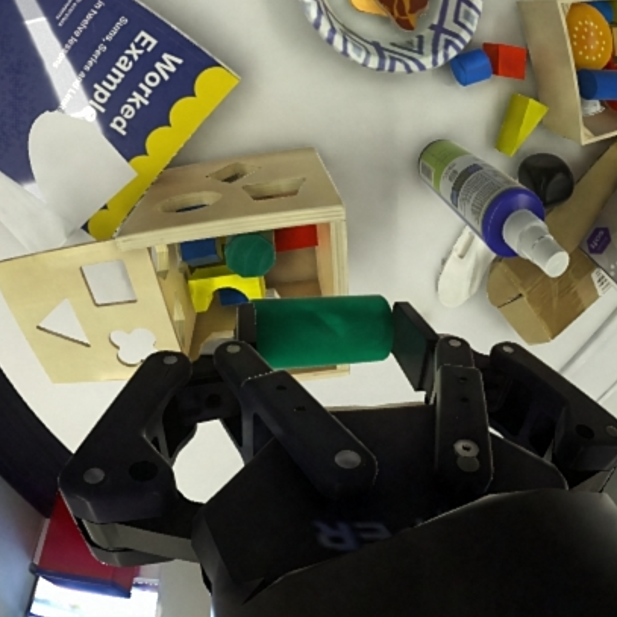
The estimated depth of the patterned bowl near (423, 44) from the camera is 11 inches.
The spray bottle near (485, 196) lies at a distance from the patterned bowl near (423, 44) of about 6 inches.
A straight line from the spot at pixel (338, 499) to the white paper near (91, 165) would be 12 inches long.
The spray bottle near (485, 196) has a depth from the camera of 10 inches.
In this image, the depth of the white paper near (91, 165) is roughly 11 inches.
